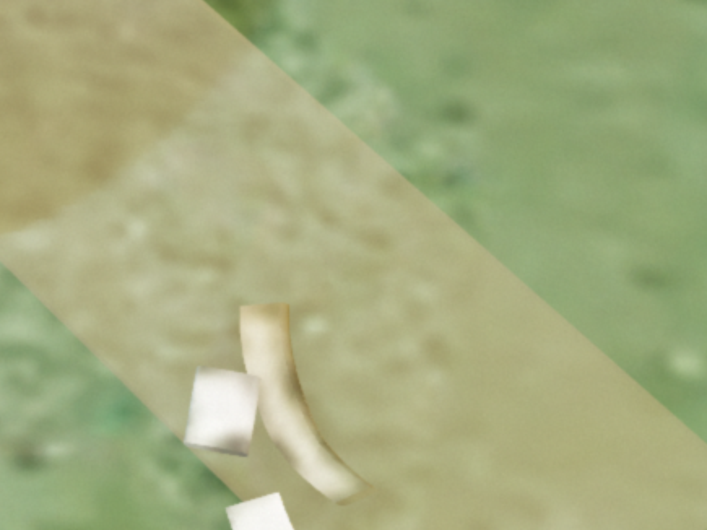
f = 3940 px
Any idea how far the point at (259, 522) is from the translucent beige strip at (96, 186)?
1.9 inches

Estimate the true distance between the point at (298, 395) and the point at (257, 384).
0.2 inches

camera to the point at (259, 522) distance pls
17.8 inches

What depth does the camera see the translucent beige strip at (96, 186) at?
18.7 inches

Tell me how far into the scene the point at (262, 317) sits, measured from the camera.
18.3 inches

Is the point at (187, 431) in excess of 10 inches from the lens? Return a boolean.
true

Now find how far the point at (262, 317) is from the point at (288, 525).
1.1 inches

